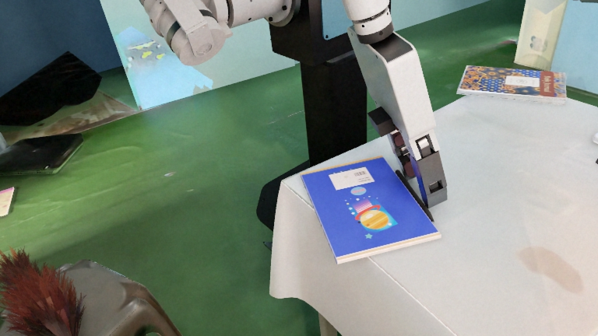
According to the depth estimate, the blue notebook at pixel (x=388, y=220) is 661 millimetres from the camera.
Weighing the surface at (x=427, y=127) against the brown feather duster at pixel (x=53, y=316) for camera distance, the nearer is the surface at (x=427, y=127).
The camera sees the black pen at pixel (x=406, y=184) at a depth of 727 millimetres.
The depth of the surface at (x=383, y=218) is 665 millimetres.
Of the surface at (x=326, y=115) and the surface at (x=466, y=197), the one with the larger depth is the surface at (x=326, y=115).
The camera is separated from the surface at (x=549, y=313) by 514 millimetres.
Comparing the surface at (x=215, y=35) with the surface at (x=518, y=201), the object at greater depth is the surface at (x=215, y=35).
